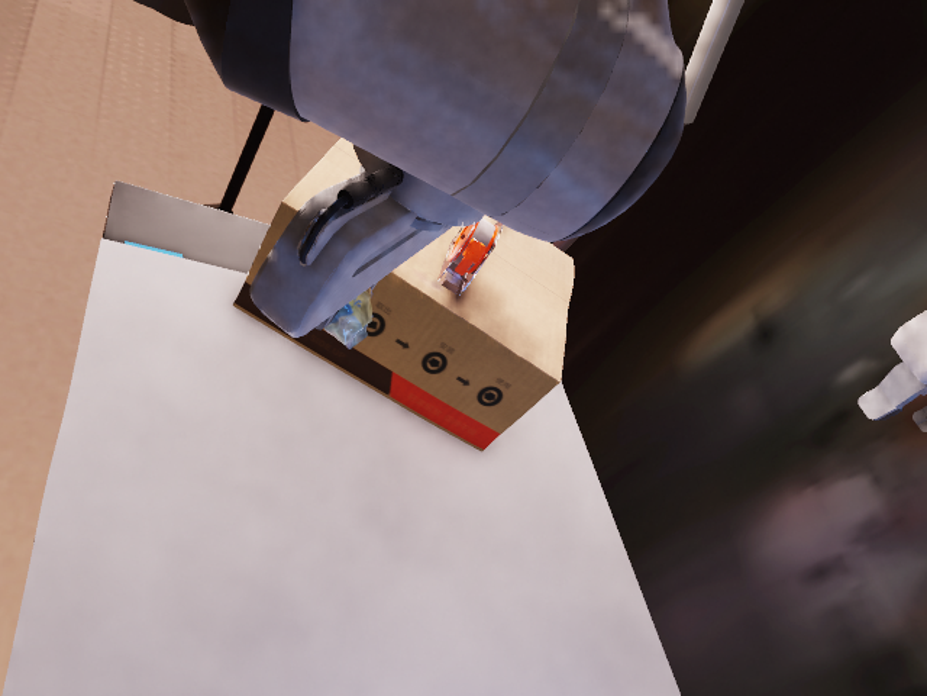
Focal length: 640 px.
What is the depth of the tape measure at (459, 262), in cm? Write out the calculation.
Real size ≈ 7.0 cm
Edge pixels: (443, 286), (489, 222)
Apparent size = √((489 − 443)² + (286 − 222)²) = 79 px
Distance from the camera = focal length × real size / apparent size = 640 × 7.0 / 79 = 56.7 cm
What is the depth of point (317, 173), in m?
0.565
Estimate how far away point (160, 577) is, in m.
0.414
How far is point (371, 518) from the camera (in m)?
0.528
